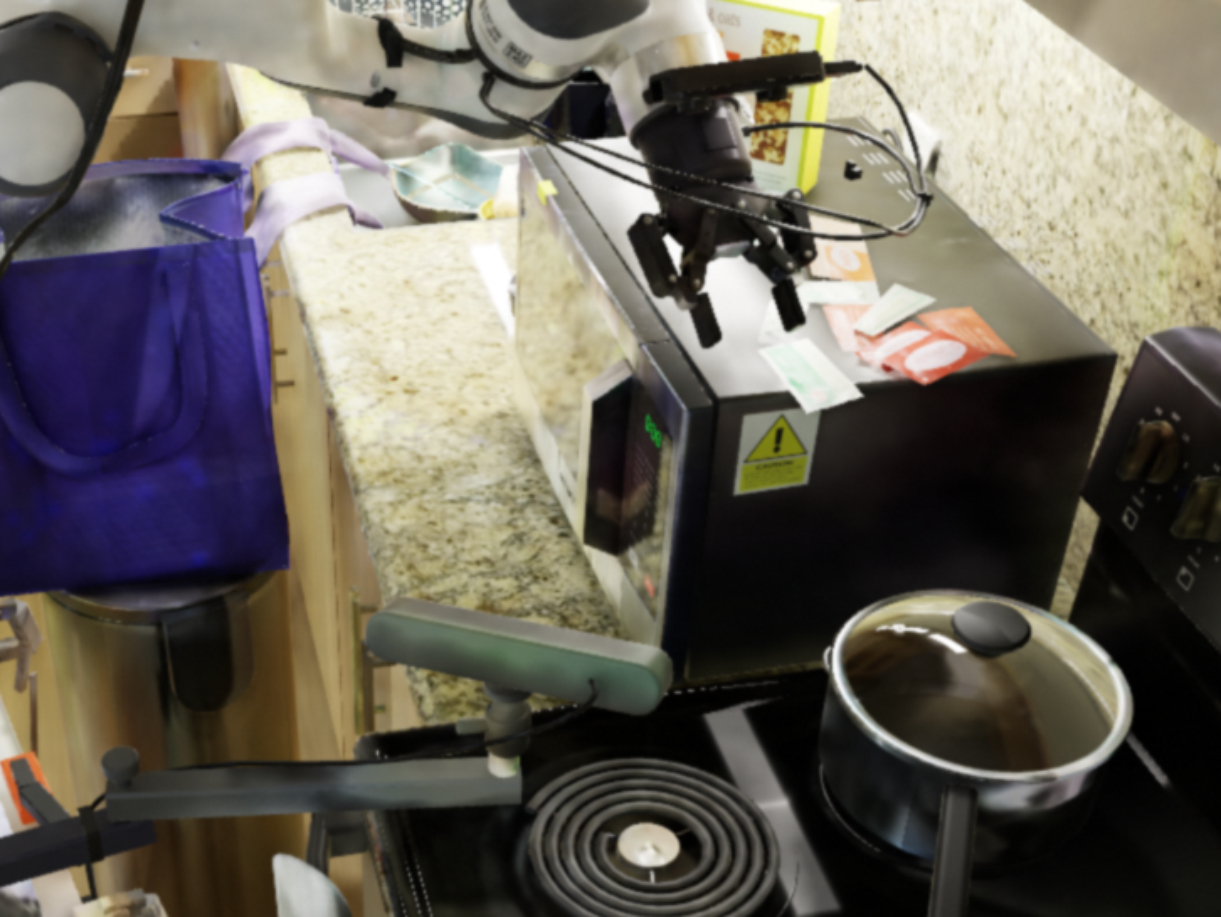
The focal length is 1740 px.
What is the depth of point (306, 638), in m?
2.871
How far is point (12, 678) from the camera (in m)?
2.792
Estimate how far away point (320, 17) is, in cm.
119.0
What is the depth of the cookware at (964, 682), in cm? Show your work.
True span ≈ 20.4 cm
Edge pixels: (832, 649), (1131, 724)
Span in pixels = sqrt((1131 - 832)^2 + (724 - 649)^2) = 308 px
Depth = focal length * true span / span in pixels = 1740 * 20.4 / 308 = 115.2 cm
